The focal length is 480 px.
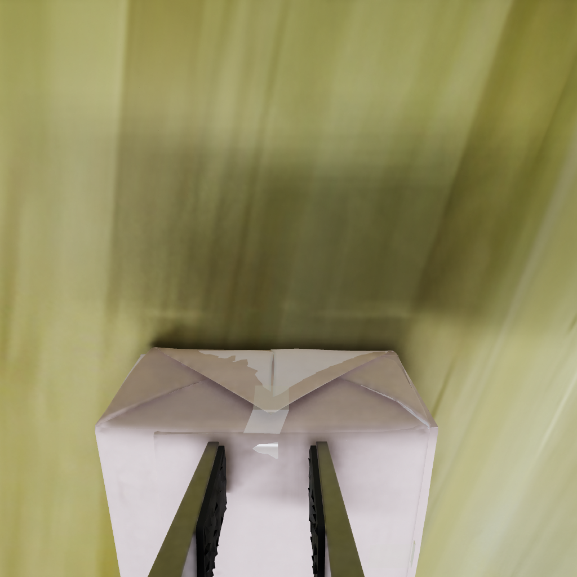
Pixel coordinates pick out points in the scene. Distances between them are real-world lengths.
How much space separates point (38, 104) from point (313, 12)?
0.11m

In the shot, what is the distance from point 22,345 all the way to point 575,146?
26.1 cm

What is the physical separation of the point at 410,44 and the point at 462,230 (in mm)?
78

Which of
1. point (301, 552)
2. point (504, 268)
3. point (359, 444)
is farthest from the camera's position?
point (504, 268)

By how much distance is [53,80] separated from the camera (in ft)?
0.60

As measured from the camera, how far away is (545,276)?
21.6 centimetres

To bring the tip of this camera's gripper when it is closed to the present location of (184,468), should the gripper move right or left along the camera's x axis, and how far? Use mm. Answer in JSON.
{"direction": "left", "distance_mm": 31}

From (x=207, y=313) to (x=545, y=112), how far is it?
16.5 cm

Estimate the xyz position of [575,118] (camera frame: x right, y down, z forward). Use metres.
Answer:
(0.114, -0.068, 0.190)

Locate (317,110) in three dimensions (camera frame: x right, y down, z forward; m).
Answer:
(0.011, -0.070, 0.189)

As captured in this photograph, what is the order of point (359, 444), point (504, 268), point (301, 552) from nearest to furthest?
point (359, 444) < point (301, 552) < point (504, 268)

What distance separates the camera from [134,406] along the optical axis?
0.593 ft

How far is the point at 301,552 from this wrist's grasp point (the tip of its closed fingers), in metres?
0.05

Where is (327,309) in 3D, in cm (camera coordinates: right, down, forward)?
(1.8, 1.0, 22.2)

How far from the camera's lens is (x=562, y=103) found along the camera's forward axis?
0.19 metres

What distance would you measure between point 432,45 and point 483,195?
63 mm

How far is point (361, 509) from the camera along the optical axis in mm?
184

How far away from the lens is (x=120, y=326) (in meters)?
0.23

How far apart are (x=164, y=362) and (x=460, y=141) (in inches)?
6.17

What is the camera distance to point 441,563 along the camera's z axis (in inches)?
11.25

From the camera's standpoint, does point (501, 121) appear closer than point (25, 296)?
Yes

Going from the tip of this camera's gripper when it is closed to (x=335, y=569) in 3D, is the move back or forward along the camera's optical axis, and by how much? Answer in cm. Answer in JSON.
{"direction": "back", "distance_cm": 6.1}

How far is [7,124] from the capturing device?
19.1 centimetres

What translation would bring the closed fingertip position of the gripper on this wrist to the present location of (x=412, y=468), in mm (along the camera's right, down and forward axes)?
(54, -1, 4)

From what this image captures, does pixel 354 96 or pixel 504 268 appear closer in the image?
pixel 354 96

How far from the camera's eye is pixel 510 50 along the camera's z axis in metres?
0.18
